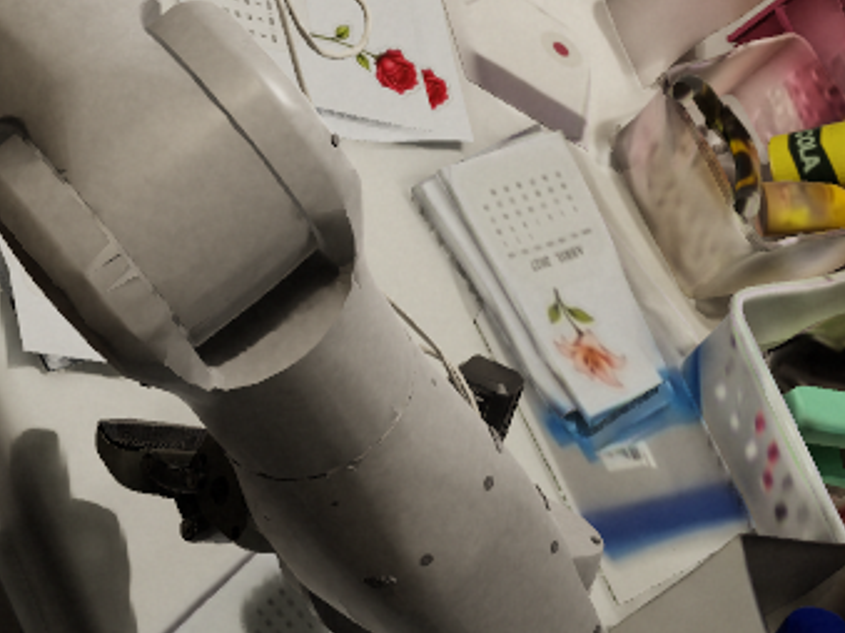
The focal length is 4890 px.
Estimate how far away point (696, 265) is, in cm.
249.8
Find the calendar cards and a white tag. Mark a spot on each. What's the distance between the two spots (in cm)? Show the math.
Calendar cards: at (524, 242), depth ≈ 244.1 cm
White tag: at (492, 16), depth ≈ 253.2 cm
Offset in the image plane ≈ 11.5 cm
Depth offset = 253.2 − 244.1 = 9.1 cm
Straight-line distance = √(offset in the image plane² + depth offset²) = √(11.5² + 9.1²) = 14.7 cm
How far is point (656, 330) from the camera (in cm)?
248.0
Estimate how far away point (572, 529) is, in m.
1.95
